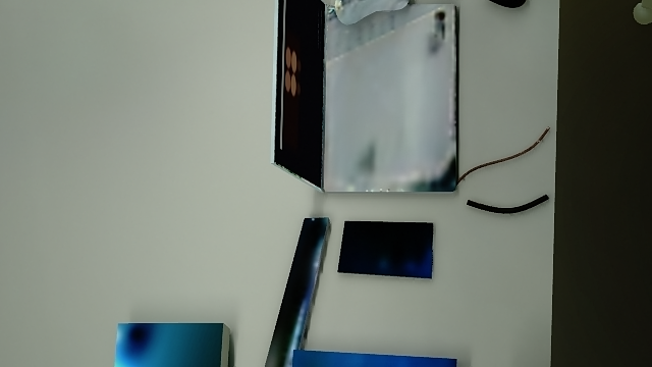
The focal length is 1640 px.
Q: Set the gripper width for the flat black rectangle: how wide is it?
A: 10 cm.
Q: how long the flat black rectangle is?
A: 16 cm.
